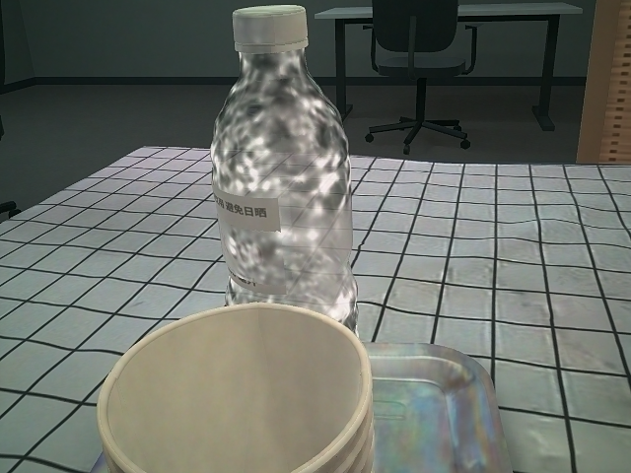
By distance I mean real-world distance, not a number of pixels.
Measured point to point, point x=285, y=51 and point x=240, y=30 are 1.8 cm apart.
Depth comparison of point x=485, y=406 and point x=285, y=51: the farther is point x=485, y=406.
Point x=240, y=30 lies at roughly 21.7 cm from the camera.
